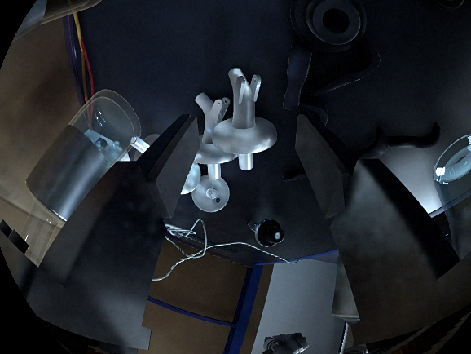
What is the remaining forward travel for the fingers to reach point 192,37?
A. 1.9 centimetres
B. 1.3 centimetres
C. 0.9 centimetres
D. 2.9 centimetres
D

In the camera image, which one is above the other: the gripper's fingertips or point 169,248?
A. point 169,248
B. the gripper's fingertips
B

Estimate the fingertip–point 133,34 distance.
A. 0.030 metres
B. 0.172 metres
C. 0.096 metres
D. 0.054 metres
C

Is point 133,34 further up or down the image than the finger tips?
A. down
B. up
B

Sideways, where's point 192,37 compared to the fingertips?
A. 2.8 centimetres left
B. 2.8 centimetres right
A

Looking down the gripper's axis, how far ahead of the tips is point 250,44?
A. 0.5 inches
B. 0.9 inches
B

